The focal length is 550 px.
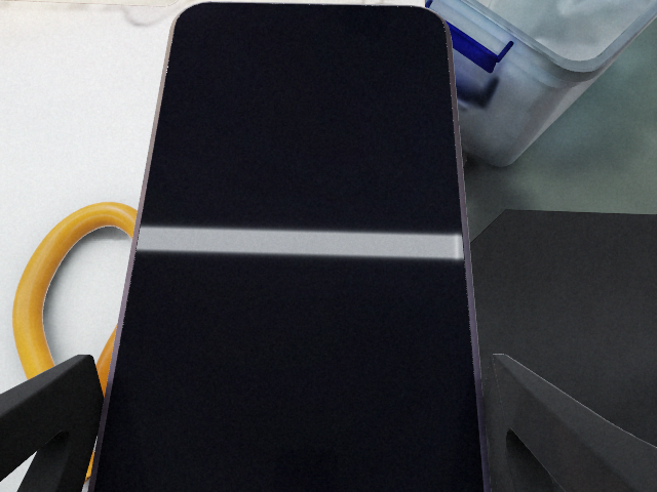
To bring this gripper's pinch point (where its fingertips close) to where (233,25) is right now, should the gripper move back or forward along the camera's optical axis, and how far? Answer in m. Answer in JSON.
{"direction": "forward", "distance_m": 0.039}

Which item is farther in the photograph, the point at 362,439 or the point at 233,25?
the point at 233,25

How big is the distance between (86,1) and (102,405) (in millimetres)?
223

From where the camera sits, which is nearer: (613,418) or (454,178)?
(454,178)

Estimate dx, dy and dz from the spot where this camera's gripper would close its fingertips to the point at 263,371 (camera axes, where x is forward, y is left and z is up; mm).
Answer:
(2, 6, 1)

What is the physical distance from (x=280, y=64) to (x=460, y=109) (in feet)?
3.216

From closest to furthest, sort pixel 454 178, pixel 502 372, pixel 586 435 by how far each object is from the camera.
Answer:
pixel 586 435
pixel 502 372
pixel 454 178

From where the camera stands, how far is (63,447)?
0.324 feet

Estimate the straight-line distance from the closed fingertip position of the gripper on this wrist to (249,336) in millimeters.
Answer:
13

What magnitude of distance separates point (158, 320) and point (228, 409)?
0.025 metres

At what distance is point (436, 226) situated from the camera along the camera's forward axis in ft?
0.418

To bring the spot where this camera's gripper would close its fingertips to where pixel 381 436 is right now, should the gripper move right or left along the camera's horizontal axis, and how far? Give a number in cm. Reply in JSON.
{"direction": "right", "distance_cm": 1.8}

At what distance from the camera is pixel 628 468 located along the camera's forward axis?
0.065 m

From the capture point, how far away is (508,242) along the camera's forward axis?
0.787 m

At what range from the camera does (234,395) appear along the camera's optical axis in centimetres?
11.2

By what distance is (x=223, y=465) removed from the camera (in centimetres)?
10.7

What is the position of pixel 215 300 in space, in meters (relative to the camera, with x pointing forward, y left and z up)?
(0.120, 0.025, -0.012)

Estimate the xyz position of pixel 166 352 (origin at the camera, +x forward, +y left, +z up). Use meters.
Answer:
(0.115, 0.034, -0.022)

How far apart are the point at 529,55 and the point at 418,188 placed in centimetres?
77.7

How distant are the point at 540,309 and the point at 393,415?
695mm

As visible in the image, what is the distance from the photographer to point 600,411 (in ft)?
2.275

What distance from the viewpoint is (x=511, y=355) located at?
28.36 inches

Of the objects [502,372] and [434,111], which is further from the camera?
[434,111]

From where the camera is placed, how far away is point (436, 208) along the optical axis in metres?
0.129

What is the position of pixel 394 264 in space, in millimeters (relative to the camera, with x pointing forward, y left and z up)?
(123, -15, -4)

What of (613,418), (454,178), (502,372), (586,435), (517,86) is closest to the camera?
(586,435)

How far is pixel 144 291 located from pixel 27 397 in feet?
0.124
